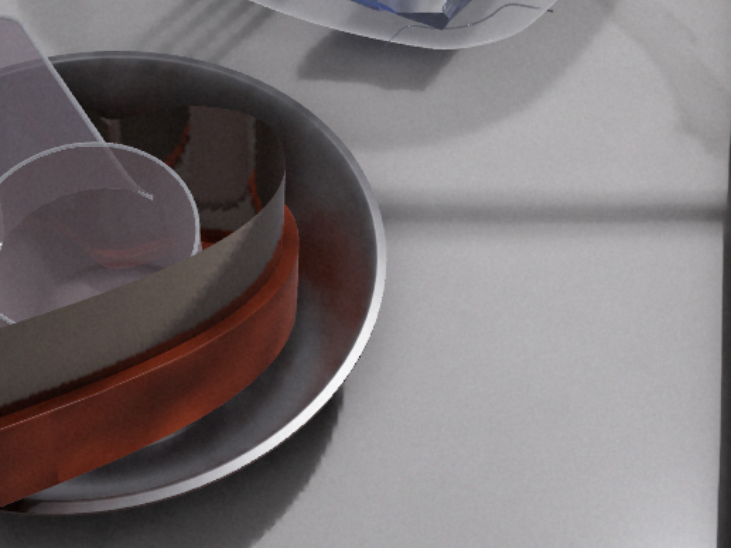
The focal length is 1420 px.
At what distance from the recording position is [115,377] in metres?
0.279

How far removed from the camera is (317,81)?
395 mm

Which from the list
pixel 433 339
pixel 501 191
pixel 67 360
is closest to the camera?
pixel 67 360

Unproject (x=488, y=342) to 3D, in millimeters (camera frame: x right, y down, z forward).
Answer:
(30, 16, 340)

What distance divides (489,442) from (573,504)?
24 millimetres

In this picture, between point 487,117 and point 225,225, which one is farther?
point 487,117

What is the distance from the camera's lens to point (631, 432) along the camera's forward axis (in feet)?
1.064

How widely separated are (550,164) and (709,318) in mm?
62

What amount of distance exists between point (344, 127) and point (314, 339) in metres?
0.080

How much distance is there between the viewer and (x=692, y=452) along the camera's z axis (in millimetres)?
321

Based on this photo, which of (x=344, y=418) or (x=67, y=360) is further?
(x=344, y=418)

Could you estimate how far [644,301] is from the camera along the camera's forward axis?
0.348 meters

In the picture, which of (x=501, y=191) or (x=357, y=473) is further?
(x=501, y=191)

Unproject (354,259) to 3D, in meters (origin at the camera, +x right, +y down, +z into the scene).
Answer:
(-0.003, -0.003, 0.327)

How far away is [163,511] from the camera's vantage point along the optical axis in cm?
31.1

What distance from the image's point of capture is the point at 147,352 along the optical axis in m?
0.283

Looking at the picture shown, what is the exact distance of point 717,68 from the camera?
399mm

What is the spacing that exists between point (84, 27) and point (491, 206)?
132 mm

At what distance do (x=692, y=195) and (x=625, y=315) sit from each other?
0.045 meters

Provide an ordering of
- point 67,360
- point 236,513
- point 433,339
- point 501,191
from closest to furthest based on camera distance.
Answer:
1. point 67,360
2. point 236,513
3. point 433,339
4. point 501,191

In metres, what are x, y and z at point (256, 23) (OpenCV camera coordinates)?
(-0.031, -0.073, 0.410)

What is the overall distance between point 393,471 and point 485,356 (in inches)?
1.52

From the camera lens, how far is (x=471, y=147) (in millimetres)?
380
